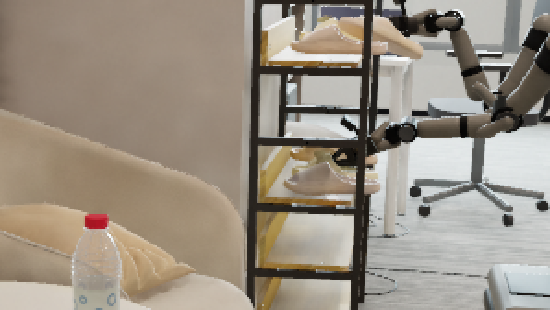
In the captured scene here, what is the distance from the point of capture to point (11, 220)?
6.699ft

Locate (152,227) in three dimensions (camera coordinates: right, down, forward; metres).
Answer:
(-0.293, 0.174, 2.444)

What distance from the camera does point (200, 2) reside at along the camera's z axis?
2.623 m

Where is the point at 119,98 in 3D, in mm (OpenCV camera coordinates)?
(-410, -148, 2697)

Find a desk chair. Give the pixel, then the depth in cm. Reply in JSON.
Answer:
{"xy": [477, 168], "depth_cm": 469.5}

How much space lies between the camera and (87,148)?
244.2cm

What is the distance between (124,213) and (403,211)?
2.336 metres

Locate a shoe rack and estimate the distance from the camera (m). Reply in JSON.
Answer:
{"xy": [312, 298], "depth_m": 3.142}

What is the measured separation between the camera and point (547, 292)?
2.945 m

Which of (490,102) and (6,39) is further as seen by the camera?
(490,102)

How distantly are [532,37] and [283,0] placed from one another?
2.677 feet

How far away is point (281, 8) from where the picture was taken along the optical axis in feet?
10.948

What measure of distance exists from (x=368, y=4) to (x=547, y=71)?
0.504 meters

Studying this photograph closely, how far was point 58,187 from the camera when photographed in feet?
8.037

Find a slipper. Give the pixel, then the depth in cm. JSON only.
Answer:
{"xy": [334, 43], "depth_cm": 285.7}

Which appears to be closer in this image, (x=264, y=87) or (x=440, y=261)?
(x=264, y=87)

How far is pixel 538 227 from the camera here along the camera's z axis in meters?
4.455

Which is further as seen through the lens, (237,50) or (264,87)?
(264,87)

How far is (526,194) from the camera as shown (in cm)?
472.0

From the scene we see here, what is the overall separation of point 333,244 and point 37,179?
3.140 feet
